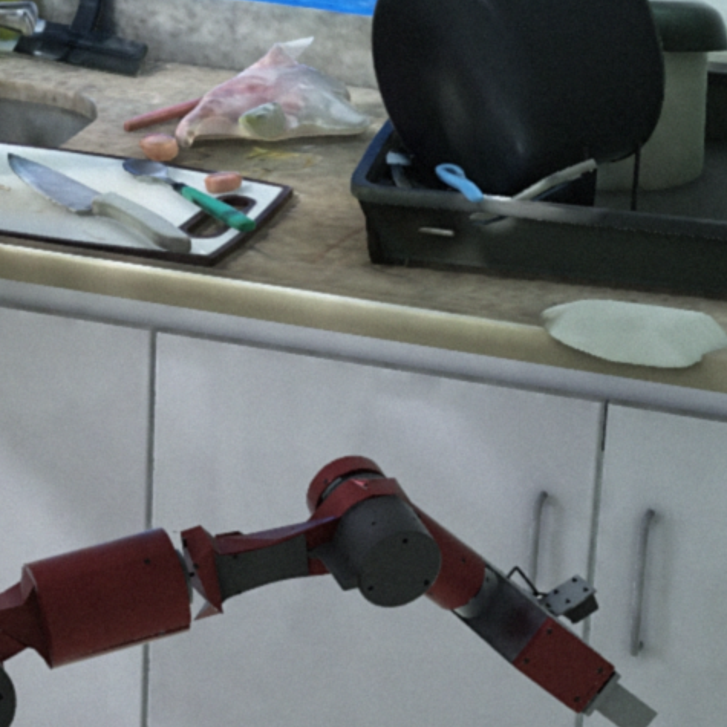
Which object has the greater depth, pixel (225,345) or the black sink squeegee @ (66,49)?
the black sink squeegee @ (66,49)

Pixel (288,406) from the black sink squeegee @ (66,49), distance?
around 2.2 feet

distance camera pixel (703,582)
around 8.3 feet

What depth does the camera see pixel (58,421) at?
around 8.8 feet

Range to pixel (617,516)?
around 8.3 feet

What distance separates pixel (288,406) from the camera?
around 8.5 feet

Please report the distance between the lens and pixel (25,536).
around 8.9 feet

